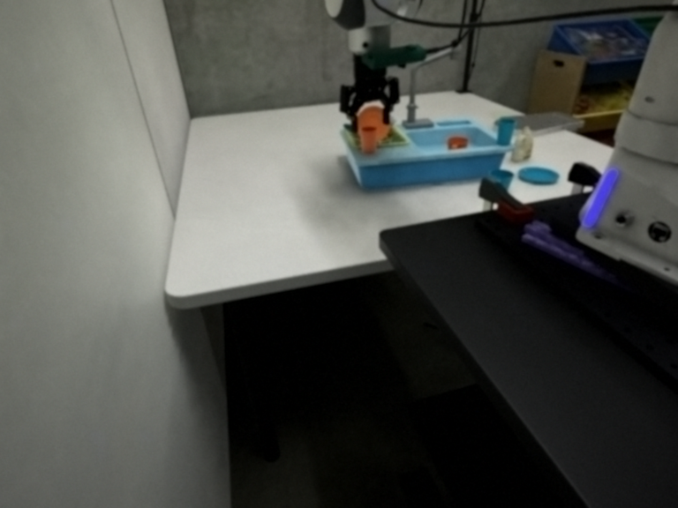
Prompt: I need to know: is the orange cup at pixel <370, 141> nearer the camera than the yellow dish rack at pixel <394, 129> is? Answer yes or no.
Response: Yes.

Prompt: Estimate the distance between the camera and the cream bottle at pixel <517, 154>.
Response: 1125 mm.

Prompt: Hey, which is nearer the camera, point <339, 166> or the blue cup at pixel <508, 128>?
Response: The blue cup at pixel <508, 128>.

